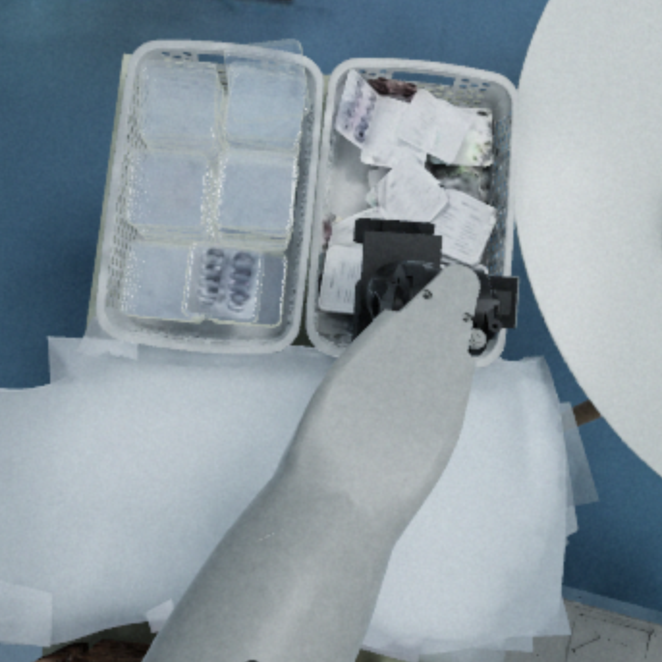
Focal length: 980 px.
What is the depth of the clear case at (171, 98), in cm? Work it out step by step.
Real span ≈ 7.3 cm
Edges: (139, 97), (216, 101)
Apparent span = √((216 - 139)² + (101 - 97)²) = 77 px
Distance from the camera = focal length · real span / apparent span = 980 · 7.3 / 77 = 92.9 cm
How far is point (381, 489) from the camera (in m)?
0.568
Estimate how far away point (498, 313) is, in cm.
67.3
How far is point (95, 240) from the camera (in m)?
1.753
